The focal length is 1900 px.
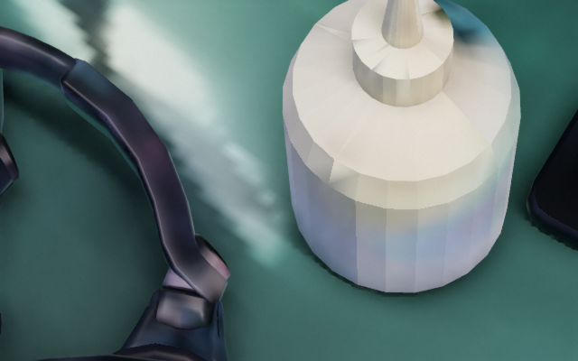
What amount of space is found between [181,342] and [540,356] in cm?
9.9

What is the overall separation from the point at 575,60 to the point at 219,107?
105 mm

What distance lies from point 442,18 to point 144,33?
137 millimetres

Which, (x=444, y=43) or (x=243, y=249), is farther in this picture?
(x=243, y=249)

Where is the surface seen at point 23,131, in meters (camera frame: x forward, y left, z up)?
(0.555, 0.078, 0.014)

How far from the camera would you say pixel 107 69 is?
0.563 m

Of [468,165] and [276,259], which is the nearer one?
[468,165]

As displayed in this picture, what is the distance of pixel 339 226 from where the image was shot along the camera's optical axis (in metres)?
0.497

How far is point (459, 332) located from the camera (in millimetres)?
523

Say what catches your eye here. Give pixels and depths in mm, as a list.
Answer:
- white bottle [404,203]: 472 mm

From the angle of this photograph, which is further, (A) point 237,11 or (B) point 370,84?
(A) point 237,11

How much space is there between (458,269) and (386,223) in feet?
0.149

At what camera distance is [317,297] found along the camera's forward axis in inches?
20.85

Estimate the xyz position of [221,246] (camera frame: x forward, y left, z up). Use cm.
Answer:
(53.7, 1.9, -1.9)

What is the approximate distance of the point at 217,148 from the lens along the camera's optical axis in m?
0.550

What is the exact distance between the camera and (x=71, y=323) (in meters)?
0.529

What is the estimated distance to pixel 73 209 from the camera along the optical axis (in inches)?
21.42

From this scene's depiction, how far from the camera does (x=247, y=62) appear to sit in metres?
0.562
